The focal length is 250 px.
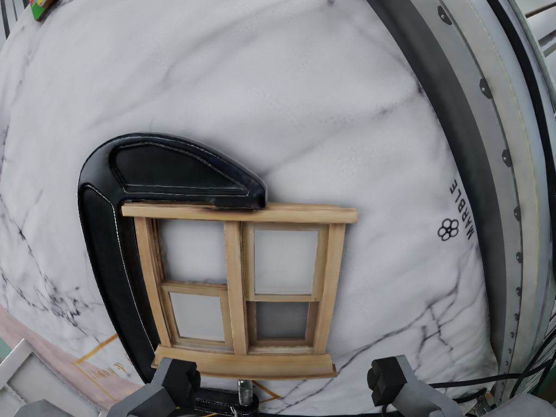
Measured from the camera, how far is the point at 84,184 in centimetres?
13.3

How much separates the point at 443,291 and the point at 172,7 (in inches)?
11.90

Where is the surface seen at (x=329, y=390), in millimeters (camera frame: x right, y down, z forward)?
(57, 200, 217)

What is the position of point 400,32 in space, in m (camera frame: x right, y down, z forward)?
(0.079, -0.113, 0.116)

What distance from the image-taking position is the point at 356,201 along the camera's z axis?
152 mm

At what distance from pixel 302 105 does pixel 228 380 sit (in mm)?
260

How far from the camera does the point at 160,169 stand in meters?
0.132

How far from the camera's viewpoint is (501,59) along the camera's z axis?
0.061m

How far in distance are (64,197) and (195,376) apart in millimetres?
177

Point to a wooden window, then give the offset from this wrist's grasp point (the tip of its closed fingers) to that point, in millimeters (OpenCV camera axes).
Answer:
(266, 343), offset (-12, 38, 89)

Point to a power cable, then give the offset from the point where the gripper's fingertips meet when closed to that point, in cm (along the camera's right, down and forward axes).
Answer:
(497,377), offset (24.8, 12.1, 6.1)

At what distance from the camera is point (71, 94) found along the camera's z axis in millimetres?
127

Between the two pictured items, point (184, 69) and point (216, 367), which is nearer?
point (184, 69)

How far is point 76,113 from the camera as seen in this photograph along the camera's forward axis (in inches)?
5.20

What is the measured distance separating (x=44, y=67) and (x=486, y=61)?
30.3 centimetres

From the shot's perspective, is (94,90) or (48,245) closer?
(94,90)

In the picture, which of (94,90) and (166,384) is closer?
(166,384)

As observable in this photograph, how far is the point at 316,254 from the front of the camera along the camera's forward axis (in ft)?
0.505

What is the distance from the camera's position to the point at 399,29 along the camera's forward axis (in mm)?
116
